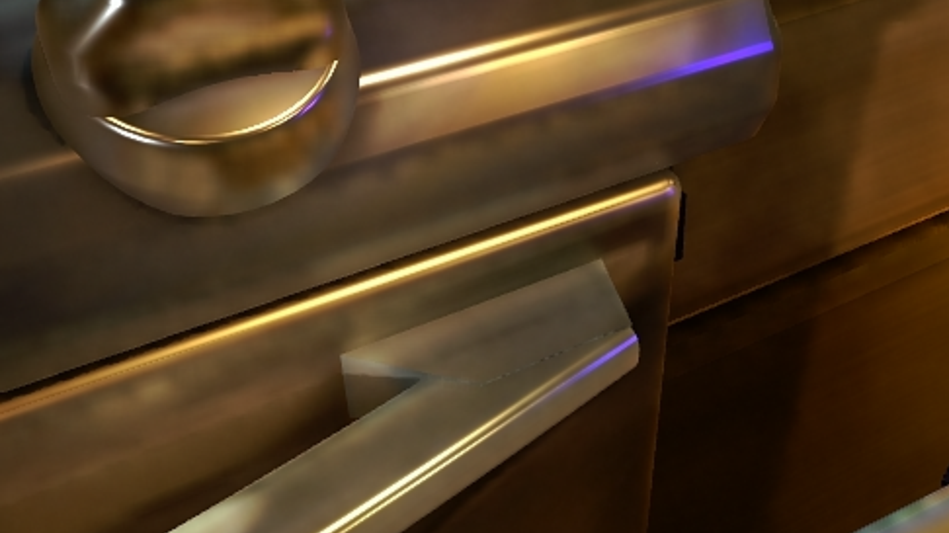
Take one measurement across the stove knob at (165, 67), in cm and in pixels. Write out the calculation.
Real size: about 4.8 cm
Edges: (37, 91), (354, 34)
Apparent size = sqrt((354 - 37)^2 + (91 - 34)^2) = 322 px
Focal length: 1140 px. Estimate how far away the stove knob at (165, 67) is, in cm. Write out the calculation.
Distance from the camera = focal length * real size / apparent size = 1140 * 4.8 / 322 = 17.0 cm
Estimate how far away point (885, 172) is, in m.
0.43
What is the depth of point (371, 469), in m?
0.20
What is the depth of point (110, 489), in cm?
20.9
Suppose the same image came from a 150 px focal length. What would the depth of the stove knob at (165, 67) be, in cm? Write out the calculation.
Distance from the camera = focal length * real size / apparent size = 150 * 4.8 / 322 = 2.2 cm
